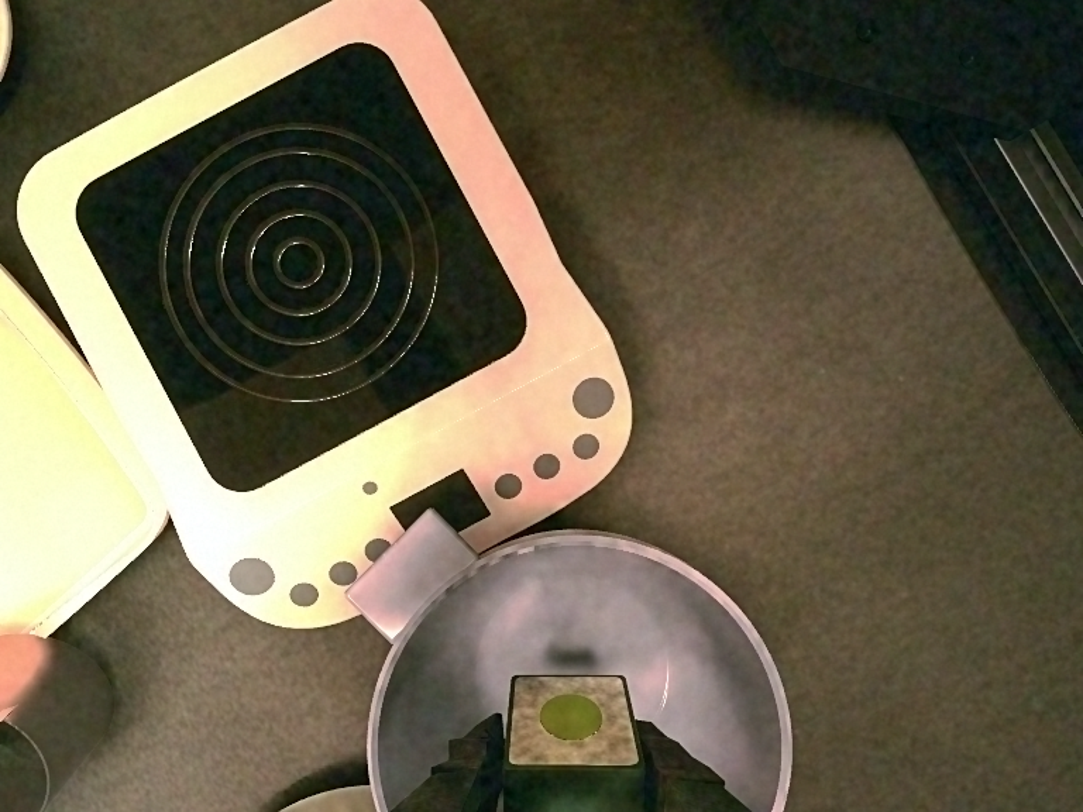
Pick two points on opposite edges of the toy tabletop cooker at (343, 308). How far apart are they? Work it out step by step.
Physical span ≈ 15.0 cm
Edge pixels: (122, 426), (537, 207)
Span in pixels = sqrt((537 - 122)^2 + (426 - 207)^2) = 469 px
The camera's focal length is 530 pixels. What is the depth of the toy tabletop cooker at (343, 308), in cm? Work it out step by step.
Depth = focal length * physical span / span in pixels = 530 * 15.0 / 469 = 17.0 cm
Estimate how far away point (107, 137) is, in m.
0.171
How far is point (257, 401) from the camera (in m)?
0.170
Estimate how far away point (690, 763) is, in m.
0.133
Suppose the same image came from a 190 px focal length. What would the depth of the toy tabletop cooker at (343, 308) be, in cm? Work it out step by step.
Depth = focal length * physical span / span in pixels = 190 * 15.0 / 469 = 6.1 cm
